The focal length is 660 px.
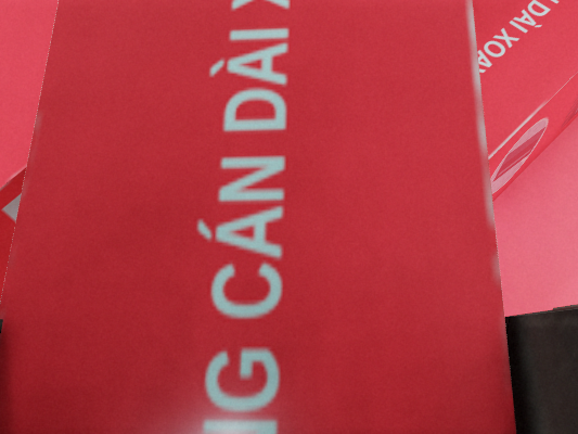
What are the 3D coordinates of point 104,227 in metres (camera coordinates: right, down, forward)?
(-0.031, 0.002, 0.112)

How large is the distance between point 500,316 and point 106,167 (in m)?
0.070

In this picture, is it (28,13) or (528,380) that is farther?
(28,13)

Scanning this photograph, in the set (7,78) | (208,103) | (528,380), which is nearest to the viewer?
(528,380)

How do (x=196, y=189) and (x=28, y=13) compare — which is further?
(x=28, y=13)

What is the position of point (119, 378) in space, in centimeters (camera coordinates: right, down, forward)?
(-2.6, 2.5, 10.2)

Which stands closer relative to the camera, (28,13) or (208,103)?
(208,103)

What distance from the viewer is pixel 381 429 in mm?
95

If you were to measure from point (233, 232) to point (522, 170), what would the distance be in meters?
0.325

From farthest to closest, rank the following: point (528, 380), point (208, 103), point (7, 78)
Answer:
point (7, 78)
point (208, 103)
point (528, 380)

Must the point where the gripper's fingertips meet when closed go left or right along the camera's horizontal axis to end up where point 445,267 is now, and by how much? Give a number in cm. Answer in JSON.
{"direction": "right", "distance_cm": 3.0}

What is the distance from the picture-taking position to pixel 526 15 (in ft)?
1.158

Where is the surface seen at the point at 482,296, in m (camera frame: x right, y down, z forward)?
(0.030, 0.012, 0.101)

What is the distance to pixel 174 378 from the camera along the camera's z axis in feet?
0.332

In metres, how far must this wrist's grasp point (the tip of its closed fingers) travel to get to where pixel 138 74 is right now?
0.049

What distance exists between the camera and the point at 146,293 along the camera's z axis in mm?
107

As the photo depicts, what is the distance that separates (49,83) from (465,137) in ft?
0.250

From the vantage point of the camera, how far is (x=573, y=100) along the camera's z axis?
37.1 cm

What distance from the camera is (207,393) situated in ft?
0.328

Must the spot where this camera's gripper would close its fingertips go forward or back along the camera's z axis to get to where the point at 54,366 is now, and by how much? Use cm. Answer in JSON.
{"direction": "back", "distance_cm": 1.8}

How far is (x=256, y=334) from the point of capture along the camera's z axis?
102 mm

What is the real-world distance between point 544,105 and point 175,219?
0.270 m

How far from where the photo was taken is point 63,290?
10.9 centimetres

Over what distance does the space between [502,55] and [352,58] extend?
251 millimetres

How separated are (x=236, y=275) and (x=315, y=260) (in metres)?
0.013

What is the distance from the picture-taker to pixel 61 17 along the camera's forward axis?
13.0cm

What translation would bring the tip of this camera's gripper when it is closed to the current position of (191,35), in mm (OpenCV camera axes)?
(-13, -52, 3)
